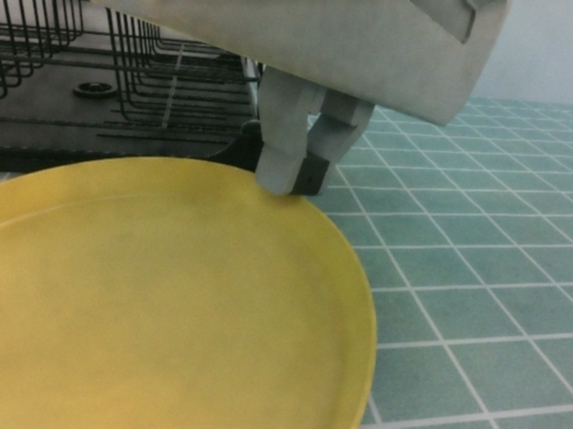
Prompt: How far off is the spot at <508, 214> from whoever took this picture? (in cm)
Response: approx. 35.2 cm

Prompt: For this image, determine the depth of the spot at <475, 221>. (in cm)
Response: approx. 33.7 cm

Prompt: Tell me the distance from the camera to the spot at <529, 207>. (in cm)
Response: approx. 36.7 cm

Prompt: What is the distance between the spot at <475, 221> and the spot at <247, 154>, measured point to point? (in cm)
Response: approx. 17.5 cm

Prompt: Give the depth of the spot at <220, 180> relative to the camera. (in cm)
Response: approx. 21.8 cm

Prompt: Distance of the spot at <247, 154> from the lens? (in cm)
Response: approx. 33.4 cm

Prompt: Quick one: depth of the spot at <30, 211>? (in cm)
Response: approx. 21.2 cm

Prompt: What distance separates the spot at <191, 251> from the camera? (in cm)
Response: approx. 19.8 cm

